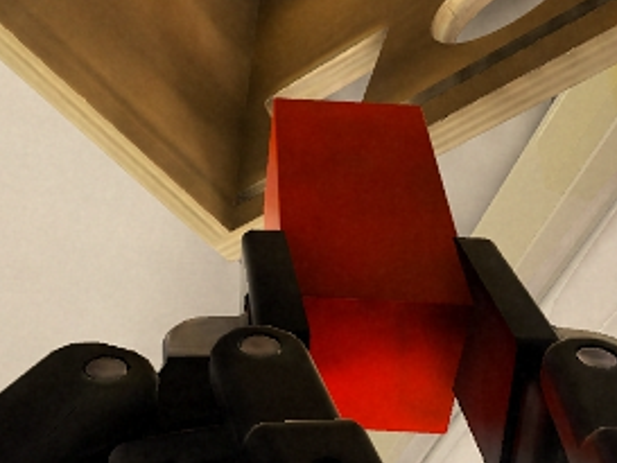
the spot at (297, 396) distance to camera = 11.7 centimetres.
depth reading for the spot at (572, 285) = 33.3 centimetres.
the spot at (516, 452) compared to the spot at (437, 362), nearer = The spot at (516, 452).
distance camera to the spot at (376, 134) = 19.7 centimetres.
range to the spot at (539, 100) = 25.2 centimetres.
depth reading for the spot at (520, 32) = 25.9 centimetres.
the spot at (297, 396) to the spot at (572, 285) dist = 23.0 centimetres.
